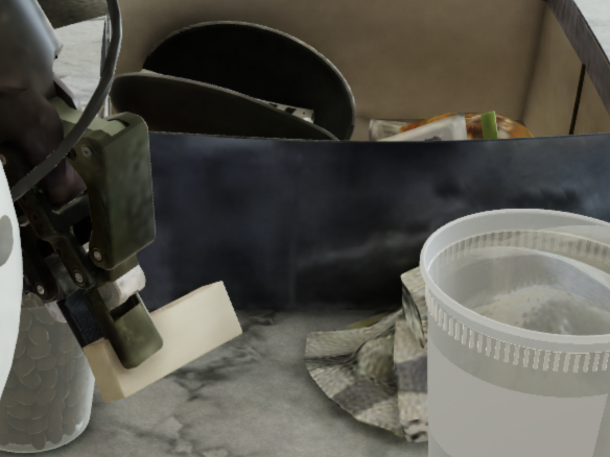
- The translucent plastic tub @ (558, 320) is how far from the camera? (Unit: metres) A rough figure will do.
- ~0.80 m
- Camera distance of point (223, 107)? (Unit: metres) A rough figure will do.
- ~1.03 m
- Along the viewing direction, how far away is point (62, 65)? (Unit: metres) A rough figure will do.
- ~1.26 m
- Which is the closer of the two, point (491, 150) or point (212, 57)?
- Point (491, 150)
